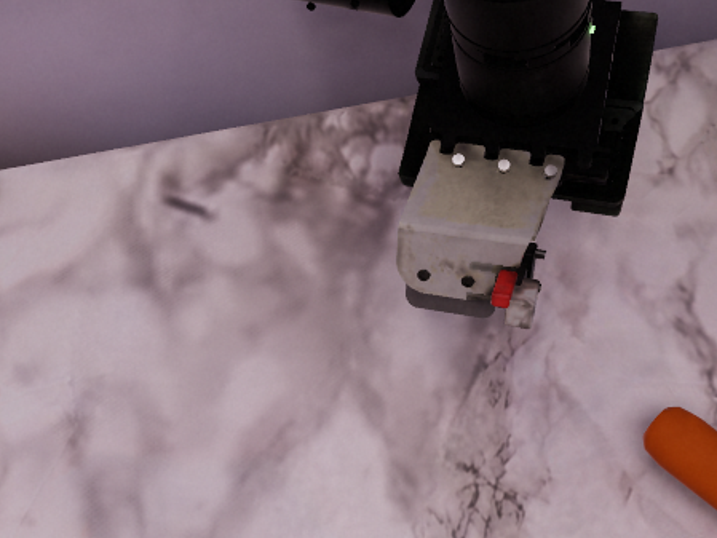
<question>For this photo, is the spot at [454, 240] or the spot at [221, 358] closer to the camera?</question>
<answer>the spot at [454, 240]</answer>
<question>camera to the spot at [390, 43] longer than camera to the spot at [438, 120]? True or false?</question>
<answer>true</answer>
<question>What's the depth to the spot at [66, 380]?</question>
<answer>493 mm</answer>
